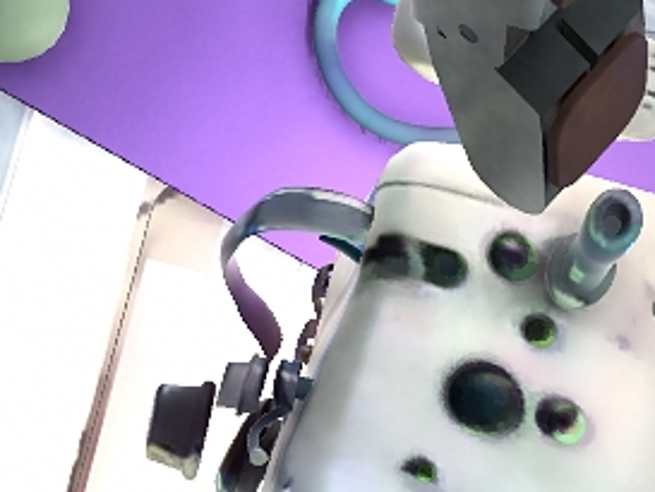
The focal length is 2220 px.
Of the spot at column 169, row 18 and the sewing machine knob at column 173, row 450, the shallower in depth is the sewing machine knob at column 173, row 450.
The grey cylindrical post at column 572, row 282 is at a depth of five hundred two millimetres.
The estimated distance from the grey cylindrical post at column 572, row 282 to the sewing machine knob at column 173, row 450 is one hundred thirty-three millimetres.
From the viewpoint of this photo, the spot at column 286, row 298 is seven hundred twenty-seven millimetres away.
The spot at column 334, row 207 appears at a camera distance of four hundred ninety-two millimetres.
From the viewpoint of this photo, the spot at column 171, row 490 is seven hundred three millimetres away.
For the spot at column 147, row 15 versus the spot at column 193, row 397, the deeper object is the spot at column 147, row 15.
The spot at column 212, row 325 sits seven hundred twenty-one millimetres from the camera.
